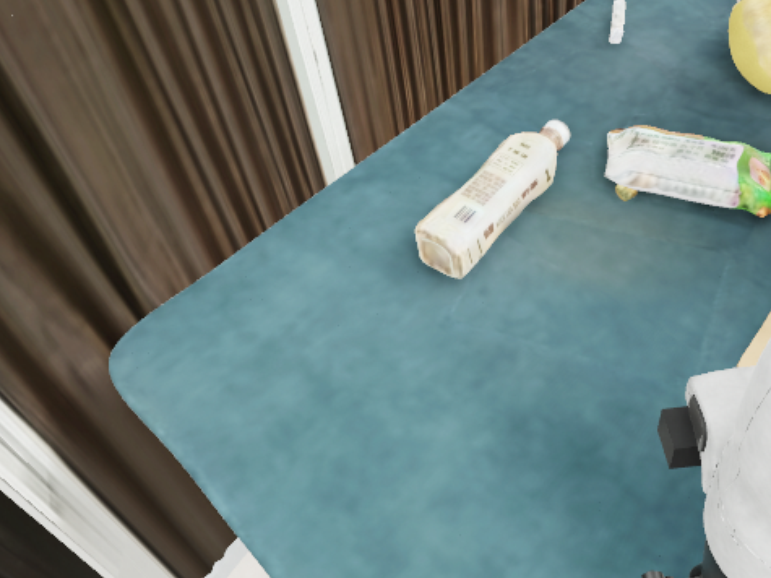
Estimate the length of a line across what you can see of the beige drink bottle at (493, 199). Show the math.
True size ≈ 6.4 cm
Opposite edges: (472, 178), (514, 220)
Size in pixels = √((514 - 472)² + (220 - 178)²) = 59 px
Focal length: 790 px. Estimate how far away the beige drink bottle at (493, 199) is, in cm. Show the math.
Depth = focal length × true size / size in pixels = 790 × 6.4 / 59 = 85.7 cm
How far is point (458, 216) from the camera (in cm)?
79.3
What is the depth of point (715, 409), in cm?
41.3
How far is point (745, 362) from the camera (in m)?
0.694
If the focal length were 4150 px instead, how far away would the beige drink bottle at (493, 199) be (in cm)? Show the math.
Depth = focal length × true size / size in pixels = 4150 × 6.4 / 59 = 450.2 cm
